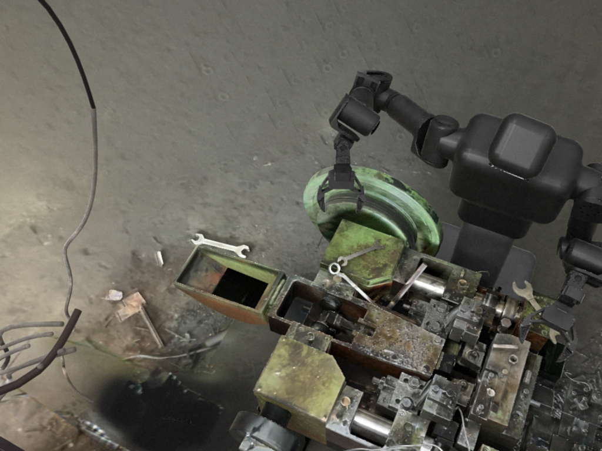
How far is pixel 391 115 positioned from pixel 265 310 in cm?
74.0

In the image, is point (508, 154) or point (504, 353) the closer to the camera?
point (508, 154)

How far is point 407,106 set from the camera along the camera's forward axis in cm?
196.9

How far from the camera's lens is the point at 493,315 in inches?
78.47

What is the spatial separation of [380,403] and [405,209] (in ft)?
2.069

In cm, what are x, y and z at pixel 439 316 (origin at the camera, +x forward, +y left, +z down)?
(199.8, -43.7, 28.8)

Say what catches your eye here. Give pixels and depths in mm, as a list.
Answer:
- large open-end wrench [528,296]: 2000 mm
- silver wrench [238,251]: 3025 mm

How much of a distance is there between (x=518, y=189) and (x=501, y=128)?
0.710 ft

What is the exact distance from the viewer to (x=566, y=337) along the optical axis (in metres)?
1.693

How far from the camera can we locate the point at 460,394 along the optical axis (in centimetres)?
185.7

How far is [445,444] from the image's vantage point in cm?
177.8

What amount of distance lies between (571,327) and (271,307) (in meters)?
0.882

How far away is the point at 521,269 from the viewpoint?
8.686 feet

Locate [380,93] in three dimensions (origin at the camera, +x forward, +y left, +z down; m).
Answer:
(2.037, -0.256, -0.424)

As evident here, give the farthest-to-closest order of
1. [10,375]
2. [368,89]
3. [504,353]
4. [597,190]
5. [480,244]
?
[480,244] → [368,89] → [504,353] → [597,190] → [10,375]

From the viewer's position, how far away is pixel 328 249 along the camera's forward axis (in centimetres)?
209.2

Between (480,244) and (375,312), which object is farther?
(480,244)

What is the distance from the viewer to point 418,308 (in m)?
2.054
